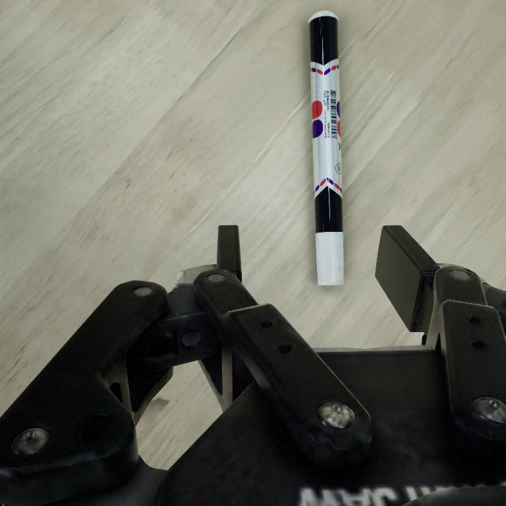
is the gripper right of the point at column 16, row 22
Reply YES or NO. YES
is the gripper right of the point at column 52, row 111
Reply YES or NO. YES
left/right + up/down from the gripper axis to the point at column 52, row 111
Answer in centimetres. The gripper should go 12.2 cm left and 3.2 cm up.
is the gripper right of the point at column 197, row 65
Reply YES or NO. YES
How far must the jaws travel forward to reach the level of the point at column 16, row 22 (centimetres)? Approx. 13.4 cm.
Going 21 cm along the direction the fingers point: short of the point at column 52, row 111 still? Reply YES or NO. NO
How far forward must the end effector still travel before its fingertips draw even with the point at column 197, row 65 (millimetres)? 122 mm in the pointing direction.
